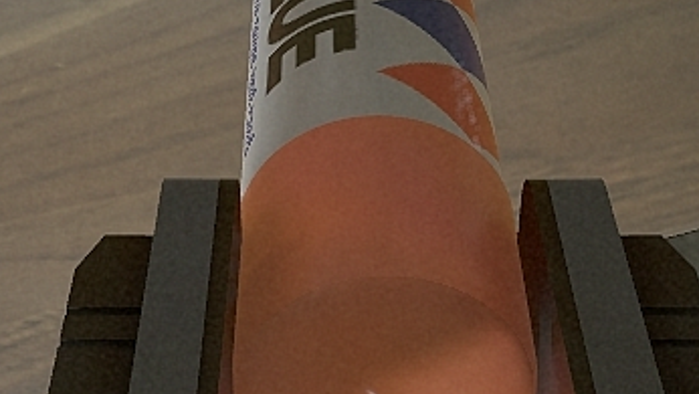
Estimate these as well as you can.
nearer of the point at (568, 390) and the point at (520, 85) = the point at (568, 390)
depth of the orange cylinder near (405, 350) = 14 cm
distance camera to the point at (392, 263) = 14 cm
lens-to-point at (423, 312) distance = 14 cm
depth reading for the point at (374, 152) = 15 cm
